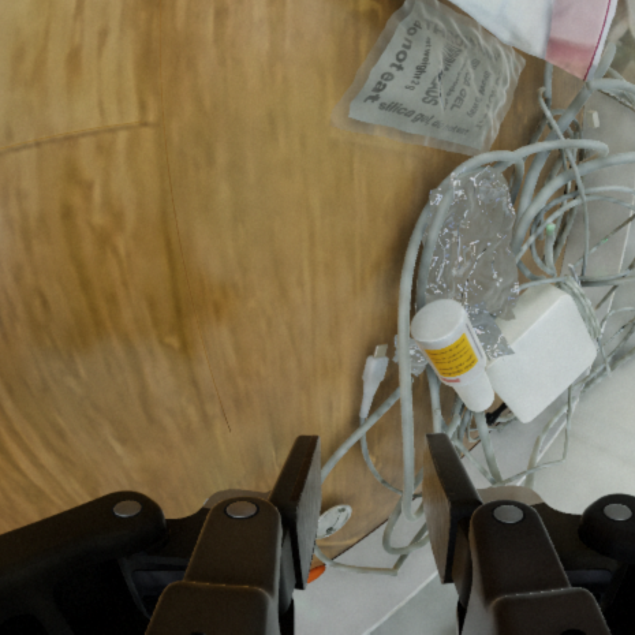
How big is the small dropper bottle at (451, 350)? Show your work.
Physical span: about 4.2 cm
Edge pixels: (428, 303), (468, 383)
Apparent span = sqrt((468 - 428)^2 + (383 - 303)^2) = 89 px
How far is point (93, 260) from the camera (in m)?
0.077
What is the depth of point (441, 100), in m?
0.132
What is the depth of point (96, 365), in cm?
8.5
